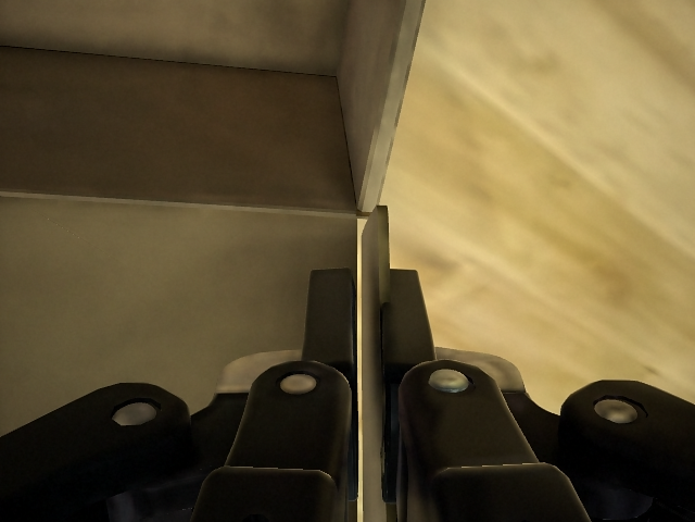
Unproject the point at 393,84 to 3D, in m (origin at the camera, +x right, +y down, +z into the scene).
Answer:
(0.010, -0.038, 0.162)

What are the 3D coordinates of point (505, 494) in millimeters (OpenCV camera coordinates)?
(13, 20, 64)

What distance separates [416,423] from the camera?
0.082m

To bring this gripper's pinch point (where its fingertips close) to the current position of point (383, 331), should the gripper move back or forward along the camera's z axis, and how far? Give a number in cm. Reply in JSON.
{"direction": "back", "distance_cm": 2.8}

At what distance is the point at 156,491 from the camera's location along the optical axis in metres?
0.082

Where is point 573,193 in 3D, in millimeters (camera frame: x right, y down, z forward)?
(84, -25, 281)

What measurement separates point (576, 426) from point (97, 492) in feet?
0.165

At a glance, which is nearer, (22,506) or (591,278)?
(22,506)

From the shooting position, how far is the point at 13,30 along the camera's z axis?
0.216 meters

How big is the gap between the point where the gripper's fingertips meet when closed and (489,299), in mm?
187

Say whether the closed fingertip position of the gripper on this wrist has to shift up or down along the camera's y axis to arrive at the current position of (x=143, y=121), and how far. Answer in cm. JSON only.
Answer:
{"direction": "up", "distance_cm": 4.7}

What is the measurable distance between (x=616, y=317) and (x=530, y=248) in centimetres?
6.2

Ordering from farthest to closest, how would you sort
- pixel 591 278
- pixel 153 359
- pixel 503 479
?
pixel 591 278
pixel 153 359
pixel 503 479

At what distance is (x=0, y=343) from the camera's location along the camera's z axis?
16.6 cm

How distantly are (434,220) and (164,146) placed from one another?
12.0 cm

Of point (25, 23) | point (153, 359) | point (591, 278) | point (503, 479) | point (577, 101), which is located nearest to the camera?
point (503, 479)

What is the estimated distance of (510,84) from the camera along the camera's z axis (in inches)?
9.78

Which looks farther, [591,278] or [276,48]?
[591,278]

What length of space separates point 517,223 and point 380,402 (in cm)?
18.5

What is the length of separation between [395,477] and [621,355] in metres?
0.272

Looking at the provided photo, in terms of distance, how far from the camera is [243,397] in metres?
0.096

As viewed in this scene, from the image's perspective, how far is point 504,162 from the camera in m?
0.269

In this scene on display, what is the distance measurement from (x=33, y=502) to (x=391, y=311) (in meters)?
0.058

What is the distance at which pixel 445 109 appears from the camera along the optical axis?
25.2cm

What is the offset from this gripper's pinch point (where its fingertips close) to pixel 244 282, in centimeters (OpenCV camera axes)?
(-2.7, -0.5, 4.2)

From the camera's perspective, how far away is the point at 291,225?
183mm

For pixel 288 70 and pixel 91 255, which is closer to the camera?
pixel 91 255
